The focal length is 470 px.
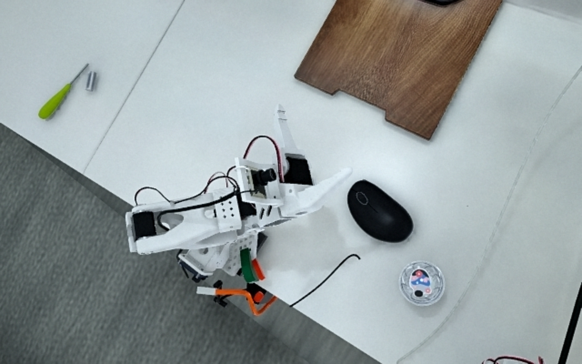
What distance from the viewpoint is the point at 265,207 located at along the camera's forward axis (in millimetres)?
562

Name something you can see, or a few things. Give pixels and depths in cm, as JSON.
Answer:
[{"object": "wooden board", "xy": [371, 65], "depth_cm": 77.1}, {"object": "black computer mouse", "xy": [362, 199], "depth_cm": 71.6}, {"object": "green handled screwdriver", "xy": [46, 108], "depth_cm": 90.3}]

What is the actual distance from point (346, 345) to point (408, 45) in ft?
3.138

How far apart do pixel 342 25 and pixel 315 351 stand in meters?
1.001

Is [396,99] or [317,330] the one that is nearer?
[396,99]

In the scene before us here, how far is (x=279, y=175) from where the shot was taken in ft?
1.738

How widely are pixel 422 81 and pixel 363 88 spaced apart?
0.308 feet

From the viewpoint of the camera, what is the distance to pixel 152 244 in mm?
569

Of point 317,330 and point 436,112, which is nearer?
point 436,112

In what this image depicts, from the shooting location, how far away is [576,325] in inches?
24.56

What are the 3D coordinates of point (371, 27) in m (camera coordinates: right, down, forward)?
(0.135, -0.258, 0.783)

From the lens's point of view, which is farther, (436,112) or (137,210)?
(436,112)

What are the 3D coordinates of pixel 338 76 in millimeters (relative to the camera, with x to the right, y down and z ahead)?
(80, -176, 781)

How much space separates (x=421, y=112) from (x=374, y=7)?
0.202 meters

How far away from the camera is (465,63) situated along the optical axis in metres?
0.734

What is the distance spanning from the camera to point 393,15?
2.551 feet

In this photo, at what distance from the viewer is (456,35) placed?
2.448ft

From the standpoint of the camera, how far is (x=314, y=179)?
55.2 cm
